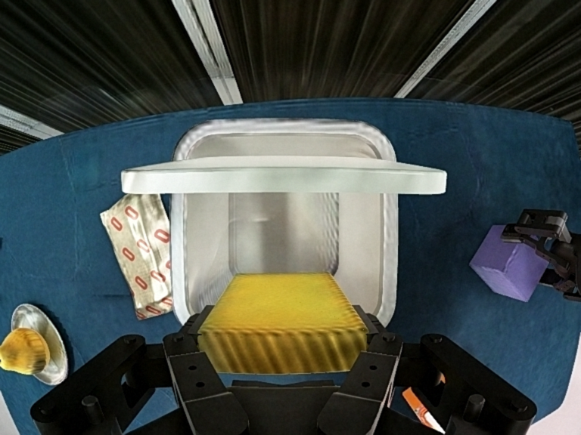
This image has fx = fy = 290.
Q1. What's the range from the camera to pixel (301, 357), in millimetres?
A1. about 109 mm

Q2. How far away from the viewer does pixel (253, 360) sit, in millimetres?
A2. about 109 mm

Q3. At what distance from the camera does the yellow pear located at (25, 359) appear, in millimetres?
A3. about 253 mm

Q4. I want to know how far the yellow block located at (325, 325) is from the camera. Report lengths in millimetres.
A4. about 117 mm

